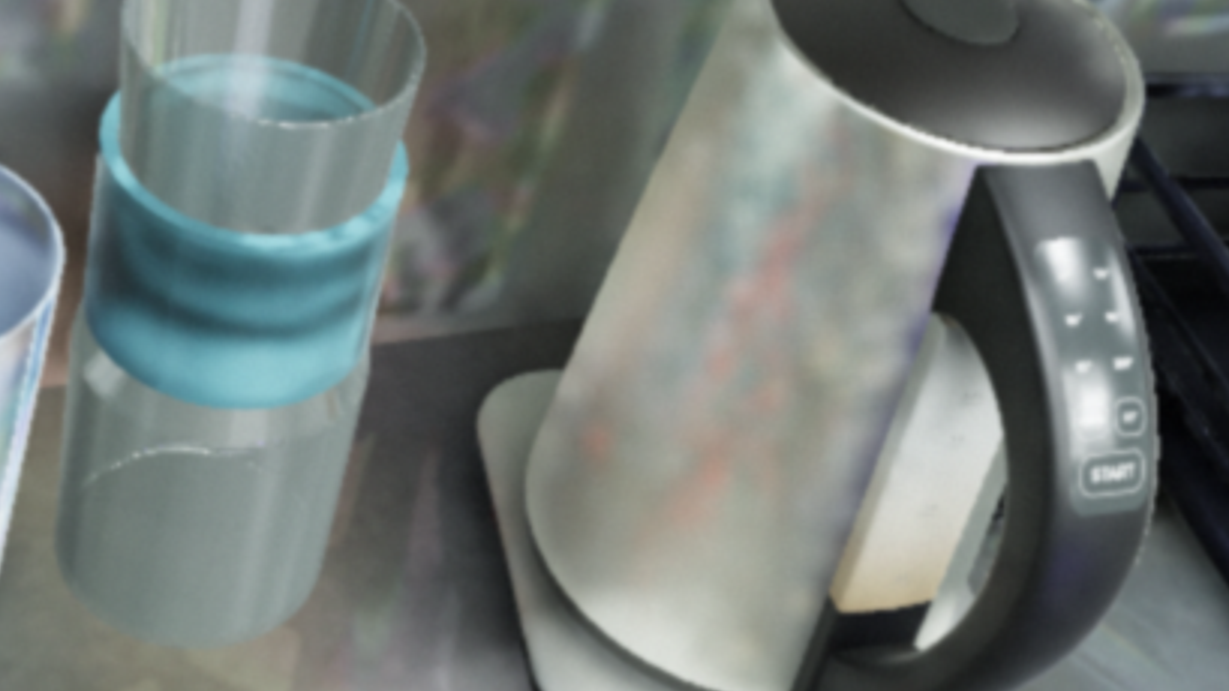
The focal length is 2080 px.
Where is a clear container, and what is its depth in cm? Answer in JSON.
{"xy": [154, 491], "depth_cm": 61.3}
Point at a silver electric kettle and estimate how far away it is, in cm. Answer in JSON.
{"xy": [812, 527], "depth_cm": 62.3}
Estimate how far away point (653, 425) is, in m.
0.63
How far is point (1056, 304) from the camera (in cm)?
53.6
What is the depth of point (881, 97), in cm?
55.7
